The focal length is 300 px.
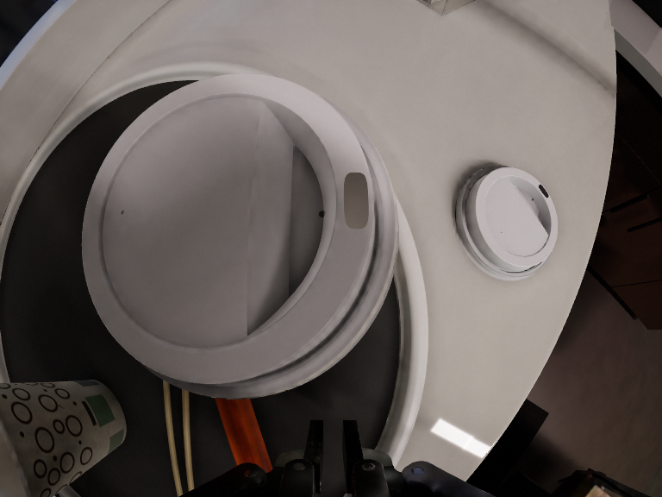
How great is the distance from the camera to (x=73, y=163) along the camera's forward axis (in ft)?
0.69

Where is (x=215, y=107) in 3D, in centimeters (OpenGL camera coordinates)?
(-2.9, 3.5, -6.6)

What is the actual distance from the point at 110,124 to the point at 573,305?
154.0 cm

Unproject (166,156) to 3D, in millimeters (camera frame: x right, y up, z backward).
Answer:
(-40, 22, -64)

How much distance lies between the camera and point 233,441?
16.0 centimetres

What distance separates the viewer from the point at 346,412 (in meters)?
0.17

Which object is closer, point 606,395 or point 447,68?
point 447,68

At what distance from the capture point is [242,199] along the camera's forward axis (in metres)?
0.06

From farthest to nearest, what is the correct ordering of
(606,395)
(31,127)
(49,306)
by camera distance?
(606,395)
(31,127)
(49,306)

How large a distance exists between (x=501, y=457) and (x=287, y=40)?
145.9 cm

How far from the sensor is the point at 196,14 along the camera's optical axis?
0.873 ft

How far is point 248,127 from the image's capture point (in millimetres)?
64

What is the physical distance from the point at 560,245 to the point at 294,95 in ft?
0.80

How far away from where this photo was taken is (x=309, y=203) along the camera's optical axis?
0.227 ft

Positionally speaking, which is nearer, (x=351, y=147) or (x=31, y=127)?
(x=351, y=147)

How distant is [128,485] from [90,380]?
0.321ft

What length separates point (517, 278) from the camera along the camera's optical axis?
191 millimetres
